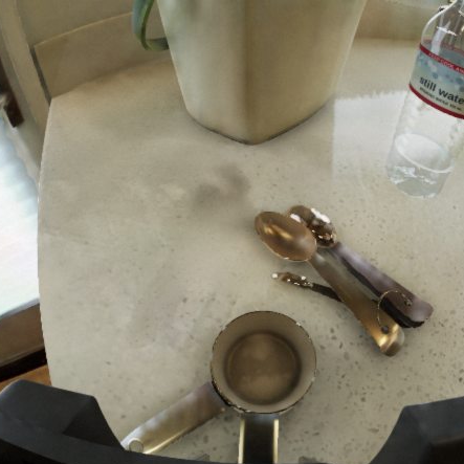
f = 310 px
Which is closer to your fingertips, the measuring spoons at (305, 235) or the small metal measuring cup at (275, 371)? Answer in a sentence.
Of the measuring spoons at (305, 235) and the small metal measuring cup at (275, 371), the manipulator's fingertips sit nearer to the small metal measuring cup.

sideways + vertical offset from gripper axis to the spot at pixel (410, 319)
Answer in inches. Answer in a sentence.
To center the spot at pixel (410, 319) on the tool axis, the gripper moves 4.1 inches to the right and 1.7 inches up.

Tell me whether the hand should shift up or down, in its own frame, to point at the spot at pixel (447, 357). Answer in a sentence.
For pointing at the spot at pixel (447, 357), the required vertical shift in the gripper's frame is up.

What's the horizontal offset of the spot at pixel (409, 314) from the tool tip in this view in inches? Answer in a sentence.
Lining my fingers up with the spot at pixel (409, 314) takes a sideways move of 4.1 inches to the right.

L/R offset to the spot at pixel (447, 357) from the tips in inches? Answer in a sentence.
The left/right gap between the gripper fingers and the spot at pixel (447, 357) measures 5.3 inches to the right.

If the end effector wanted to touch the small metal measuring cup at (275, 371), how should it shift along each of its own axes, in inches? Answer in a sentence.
Measured from the fingertips in the gripper's frame, the small metal measuring cup at (275, 371) lies 0.5 inches to the right, 0.9 inches up and 2.1 inches forward.

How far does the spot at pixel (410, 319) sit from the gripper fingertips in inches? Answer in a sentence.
The spot at pixel (410, 319) is located 5.3 inches from the end effector's fingertips.

